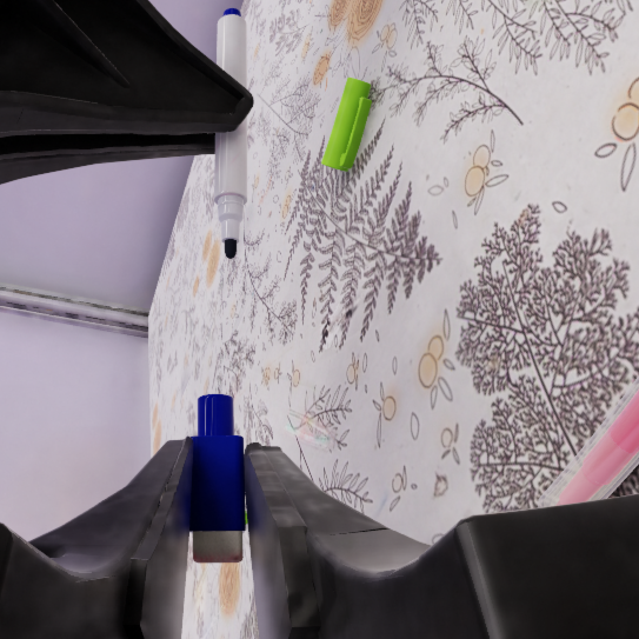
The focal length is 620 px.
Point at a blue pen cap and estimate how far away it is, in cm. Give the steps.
Pixel: (219, 448)
Edges: (217, 394), (217, 562)
Apparent span = 562 - 394 = 168 px
Real span ≈ 4.0 cm
Distance from the camera = focal length × real span / apparent span = 620 × 4.0 / 168 = 14.8 cm
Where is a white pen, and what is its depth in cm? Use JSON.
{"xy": [227, 205], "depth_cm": 16.4}
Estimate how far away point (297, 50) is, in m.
0.384
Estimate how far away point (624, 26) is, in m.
0.120
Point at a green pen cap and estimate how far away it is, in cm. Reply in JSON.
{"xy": [344, 155], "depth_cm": 26.5}
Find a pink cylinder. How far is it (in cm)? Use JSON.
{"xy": [581, 480], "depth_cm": 10.5}
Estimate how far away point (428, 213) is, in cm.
20.1
